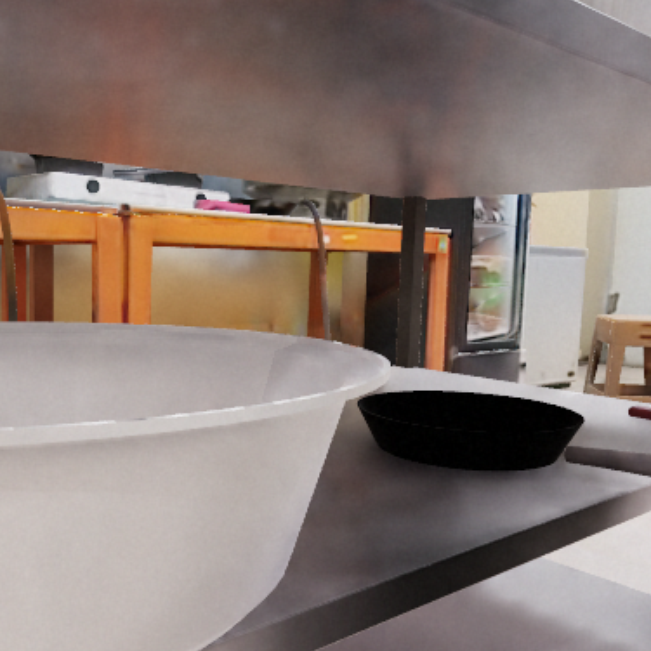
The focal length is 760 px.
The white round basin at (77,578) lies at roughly 30.5 centimetres from the camera.
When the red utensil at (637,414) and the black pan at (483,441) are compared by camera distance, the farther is the red utensil.
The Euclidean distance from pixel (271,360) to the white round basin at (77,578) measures 32.1 centimetres.
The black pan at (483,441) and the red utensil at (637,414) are 45.0 centimetres apart.
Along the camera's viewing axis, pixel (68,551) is 29.8 centimetres out.
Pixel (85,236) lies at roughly 215.5 centimetres from the camera.
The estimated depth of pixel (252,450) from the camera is 34.7 centimetres.
